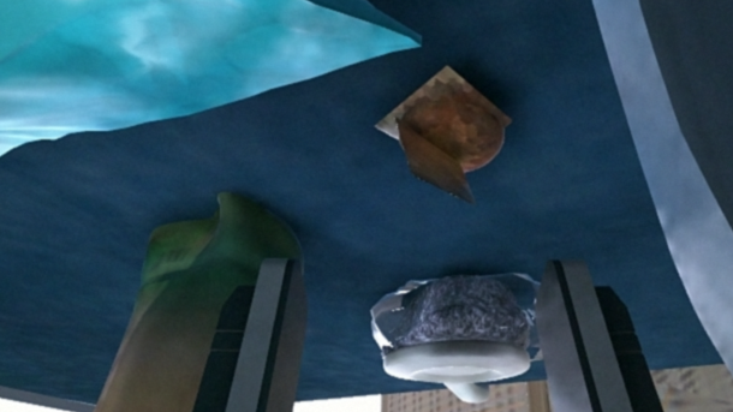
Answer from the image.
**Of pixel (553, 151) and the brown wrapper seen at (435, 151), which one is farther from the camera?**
Pixel (553, 151) is more distant.

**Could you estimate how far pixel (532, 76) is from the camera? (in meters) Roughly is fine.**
Estimated at 0.14 m.

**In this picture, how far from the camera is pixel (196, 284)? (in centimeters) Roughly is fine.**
It's roughly 20 cm from the lens.

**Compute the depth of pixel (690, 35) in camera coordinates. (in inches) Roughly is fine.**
The camera is 3 in from pixel (690, 35).

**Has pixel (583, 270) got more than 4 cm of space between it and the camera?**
yep

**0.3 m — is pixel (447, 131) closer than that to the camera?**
yep

